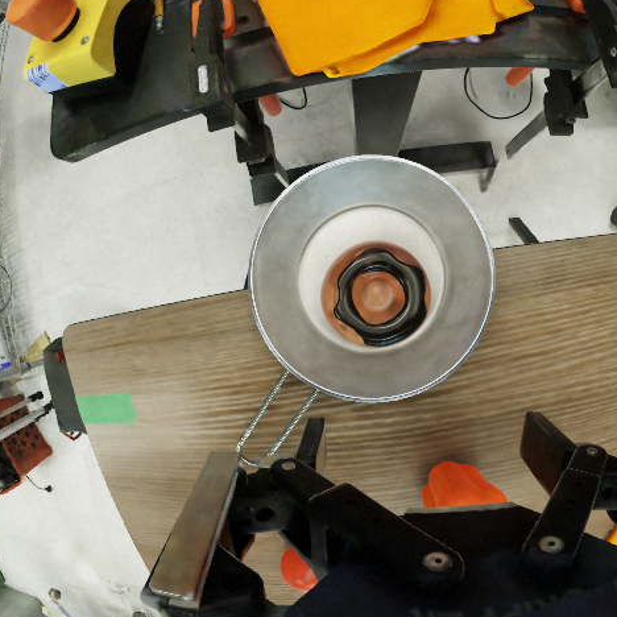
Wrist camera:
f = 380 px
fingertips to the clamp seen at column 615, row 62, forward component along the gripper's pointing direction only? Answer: 3.6 cm
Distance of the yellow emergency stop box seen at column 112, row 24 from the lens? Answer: 16.6 cm
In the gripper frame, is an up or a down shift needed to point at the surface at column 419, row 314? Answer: up
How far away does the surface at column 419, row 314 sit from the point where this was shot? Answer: 19.5 cm
